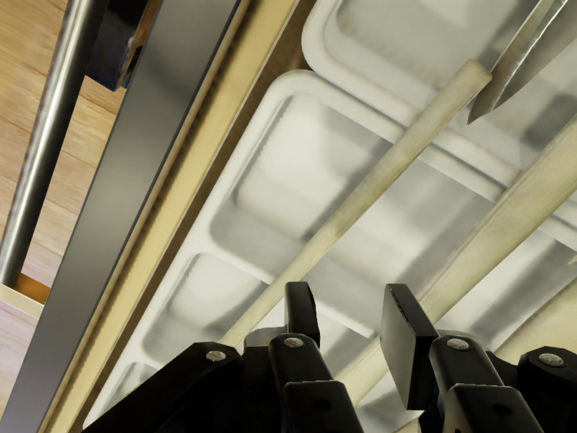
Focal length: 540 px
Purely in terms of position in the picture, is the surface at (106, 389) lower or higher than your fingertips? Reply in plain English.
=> In the picture, the surface at (106, 389) appears lower than the fingertips.
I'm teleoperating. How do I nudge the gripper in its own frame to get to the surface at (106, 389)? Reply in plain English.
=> It's 11.9 cm left, 12.0 cm down and 12.5 cm forward.
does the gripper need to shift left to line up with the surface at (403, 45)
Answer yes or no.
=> No
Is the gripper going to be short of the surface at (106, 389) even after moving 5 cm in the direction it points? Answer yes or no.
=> Yes
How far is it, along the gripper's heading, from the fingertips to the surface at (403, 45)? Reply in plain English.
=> 10.2 cm.
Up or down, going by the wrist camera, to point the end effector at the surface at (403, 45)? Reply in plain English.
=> Up.
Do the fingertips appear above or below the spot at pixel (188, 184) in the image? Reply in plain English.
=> The fingertips appear below the spot at pixel (188, 184) in the image.
